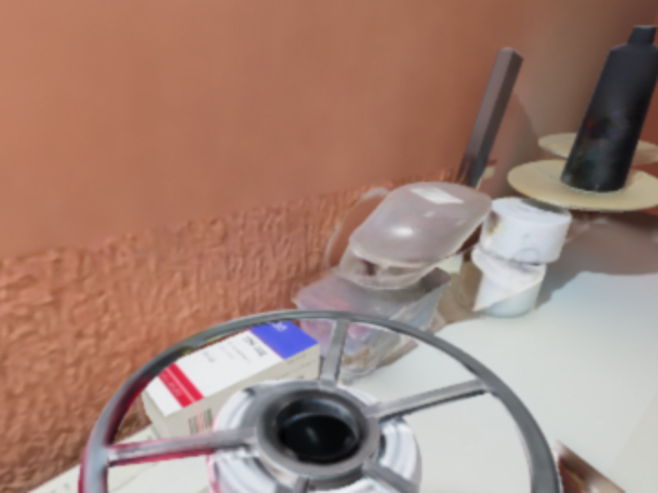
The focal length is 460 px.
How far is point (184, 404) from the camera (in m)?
0.26
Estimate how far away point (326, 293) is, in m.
0.34
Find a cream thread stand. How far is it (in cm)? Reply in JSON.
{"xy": [549, 188], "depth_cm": 38.7}
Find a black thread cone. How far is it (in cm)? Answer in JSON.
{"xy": [622, 115], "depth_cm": 34.1}
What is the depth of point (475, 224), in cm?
28.9
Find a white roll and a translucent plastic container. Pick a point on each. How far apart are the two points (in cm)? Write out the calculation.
White roll: at (484, 282), depth ≈ 38.0 cm
Translucent plastic container: at (415, 222), depth ≈ 28.7 cm
Difference in the image plane ≈ 8.8 cm
Depth difference = 38.0 - 28.7 = 9.3 cm
Distance = sqrt(difference in the image plane^2 + depth difference^2) = sqrt(8.8^2 + 9.3^2) = 12.8 cm
